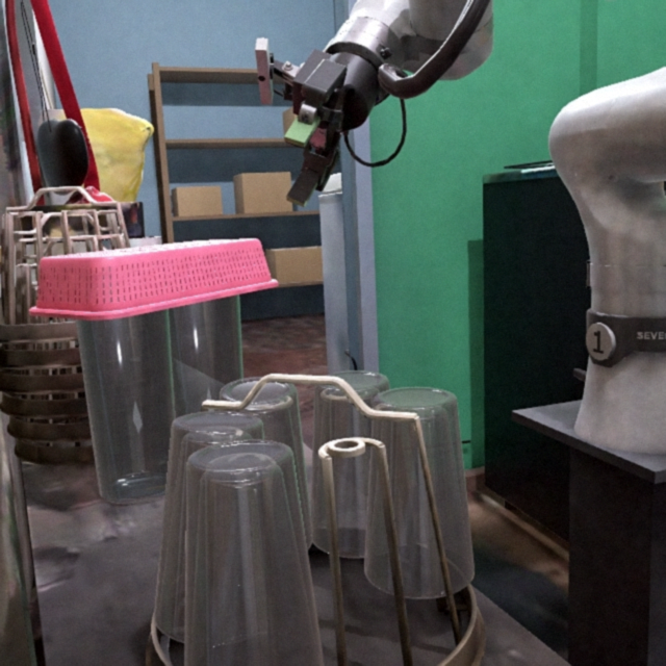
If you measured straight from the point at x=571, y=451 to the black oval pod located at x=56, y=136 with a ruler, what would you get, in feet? 3.2ft
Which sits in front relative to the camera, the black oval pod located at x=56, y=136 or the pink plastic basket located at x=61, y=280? the pink plastic basket
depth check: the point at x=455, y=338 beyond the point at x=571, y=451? yep
